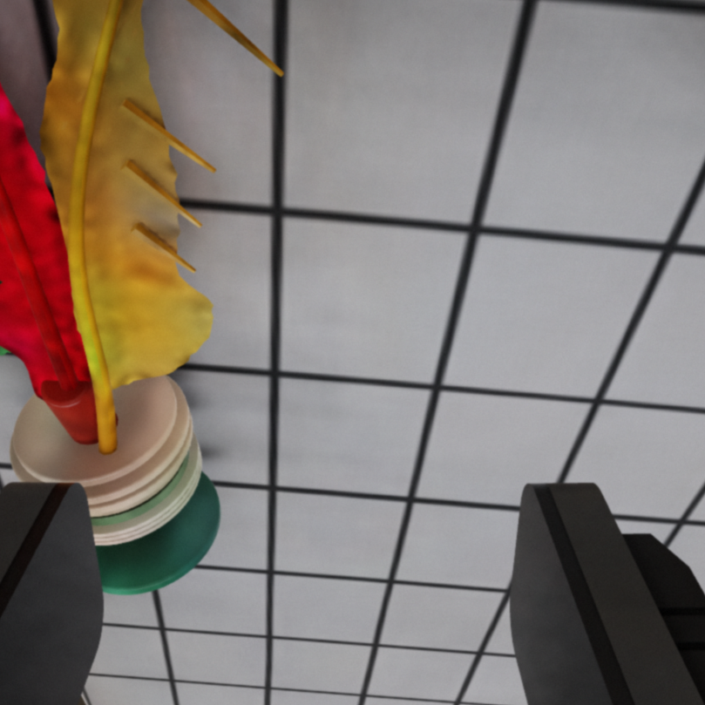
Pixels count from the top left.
State how much farther from the camera pixel (562,233) is than pixel (548,88). Measure in centimeters. No need to be exact. Number only.
=> 2
i need the depth for pixel (371,292)
Measure in centimeters. No need to be exact. Number only.
=> 18
What's the length of the vector from pixel (629,192) to pixel (338,312) (centimeters)? No need to be exact. Number only.
=> 6
Measure pixel (371,292) to pixel (562,233), straight line. Measure in centimeters. No need to be exact. Number only.
=> 4
Camera-to-pixel (338,312) range (centimeters)? No need to be exact. Number only.
=> 18
